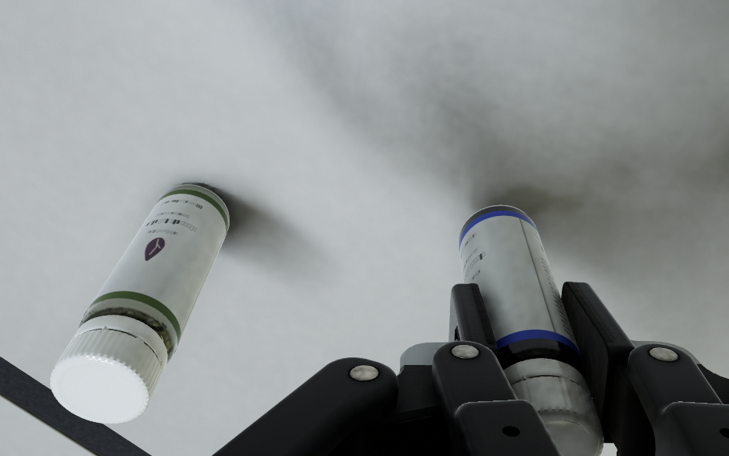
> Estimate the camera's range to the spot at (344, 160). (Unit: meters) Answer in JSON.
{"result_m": 0.211}
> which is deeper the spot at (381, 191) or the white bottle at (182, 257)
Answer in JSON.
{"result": "spot at (381, 191)"}
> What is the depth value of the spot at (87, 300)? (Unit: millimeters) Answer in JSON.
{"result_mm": 250}
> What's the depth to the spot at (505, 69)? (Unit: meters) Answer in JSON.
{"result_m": 0.192}
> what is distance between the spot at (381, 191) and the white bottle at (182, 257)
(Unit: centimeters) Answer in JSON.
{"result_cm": 6.6}
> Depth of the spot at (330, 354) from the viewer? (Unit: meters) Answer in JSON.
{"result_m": 0.258}
